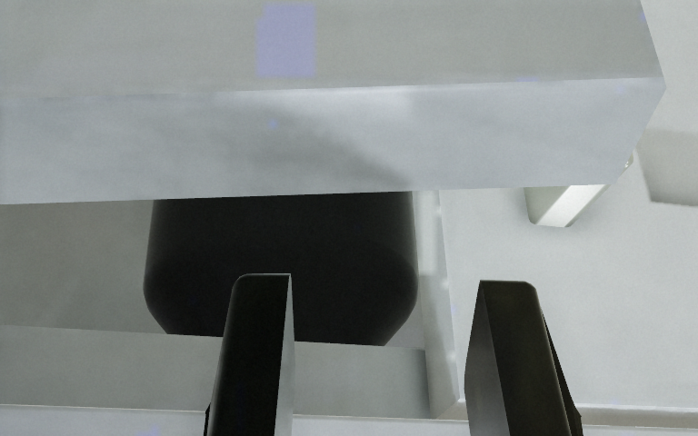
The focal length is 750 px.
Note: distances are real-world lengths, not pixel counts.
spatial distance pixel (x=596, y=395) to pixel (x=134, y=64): 132 mm
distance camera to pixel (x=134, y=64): 72 mm
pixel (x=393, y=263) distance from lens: 424 mm
